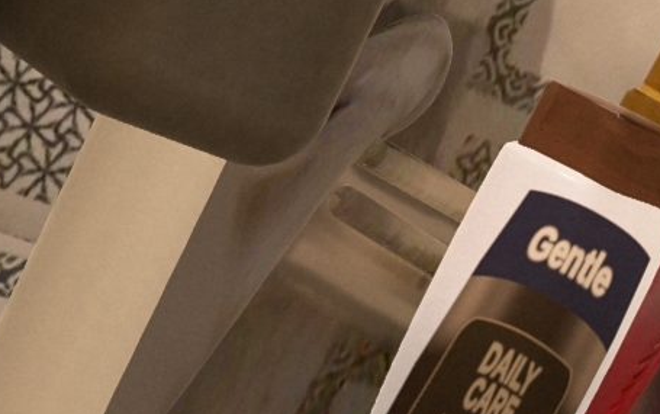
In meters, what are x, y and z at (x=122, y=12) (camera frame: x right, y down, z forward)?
(-0.056, -0.053, 0.712)

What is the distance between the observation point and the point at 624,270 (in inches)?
40.12

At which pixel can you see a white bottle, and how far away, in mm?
(493, 346), 1010 mm

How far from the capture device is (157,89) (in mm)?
721

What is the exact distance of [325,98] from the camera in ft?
2.473

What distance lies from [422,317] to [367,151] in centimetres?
29.1

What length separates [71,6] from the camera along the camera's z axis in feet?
2.358

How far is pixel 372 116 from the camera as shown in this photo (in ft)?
4.226

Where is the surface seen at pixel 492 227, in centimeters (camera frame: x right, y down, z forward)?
(6.2, 0.8, 100.7)

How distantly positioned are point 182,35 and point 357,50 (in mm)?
63

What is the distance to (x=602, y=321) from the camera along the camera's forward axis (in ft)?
3.354

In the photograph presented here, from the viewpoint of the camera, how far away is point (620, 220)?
1011mm

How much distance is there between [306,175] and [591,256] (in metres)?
0.294

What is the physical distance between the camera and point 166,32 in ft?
2.345
